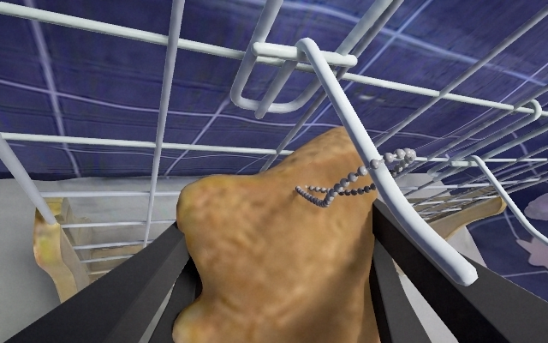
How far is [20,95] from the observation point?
190mm

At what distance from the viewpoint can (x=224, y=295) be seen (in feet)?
0.271

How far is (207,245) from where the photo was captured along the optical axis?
0.080 metres

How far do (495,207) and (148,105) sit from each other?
411 millimetres

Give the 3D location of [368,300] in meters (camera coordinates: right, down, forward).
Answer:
(0.032, 0.043, 0.099)

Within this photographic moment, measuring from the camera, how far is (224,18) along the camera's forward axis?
0.476 ft

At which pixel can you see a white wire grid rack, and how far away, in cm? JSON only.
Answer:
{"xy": [68, 247], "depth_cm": 18.5}

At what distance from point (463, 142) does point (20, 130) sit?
1.776 feet

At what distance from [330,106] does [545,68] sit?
232mm

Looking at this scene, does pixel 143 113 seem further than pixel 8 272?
No

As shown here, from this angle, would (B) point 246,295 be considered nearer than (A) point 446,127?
Yes

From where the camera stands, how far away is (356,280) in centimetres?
9.2

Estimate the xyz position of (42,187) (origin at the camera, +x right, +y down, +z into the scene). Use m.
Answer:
(-0.267, 0.018, 0.338)

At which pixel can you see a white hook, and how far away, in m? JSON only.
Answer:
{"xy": [303, 46], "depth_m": 0.075}

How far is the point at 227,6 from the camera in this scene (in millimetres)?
140

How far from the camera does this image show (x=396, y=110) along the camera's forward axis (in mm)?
294

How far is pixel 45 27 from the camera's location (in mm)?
139

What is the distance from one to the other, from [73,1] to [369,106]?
231 millimetres

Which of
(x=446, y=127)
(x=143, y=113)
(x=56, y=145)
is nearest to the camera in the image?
(x=143, y=113)
